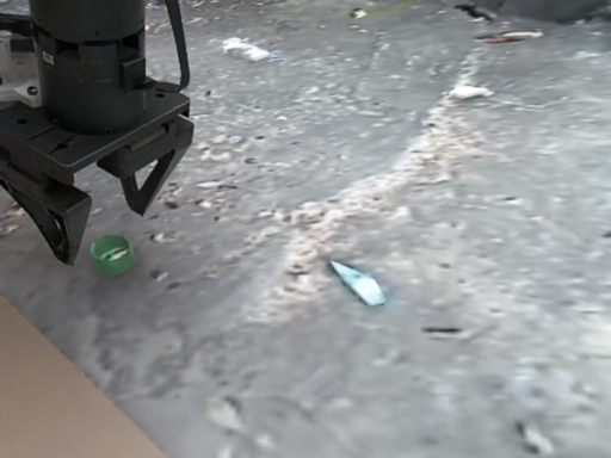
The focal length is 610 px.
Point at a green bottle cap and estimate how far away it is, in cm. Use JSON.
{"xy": [111, 260], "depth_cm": 41.3}
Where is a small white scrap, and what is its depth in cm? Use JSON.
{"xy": [455, 92], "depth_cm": 63.5}
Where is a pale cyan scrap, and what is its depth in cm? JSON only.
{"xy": [364, 289], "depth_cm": 39.3}
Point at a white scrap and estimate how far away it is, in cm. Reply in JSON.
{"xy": [244, 47], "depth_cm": 77.0}
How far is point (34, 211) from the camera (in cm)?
37.0
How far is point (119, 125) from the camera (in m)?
0.339
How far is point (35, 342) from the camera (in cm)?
34.2
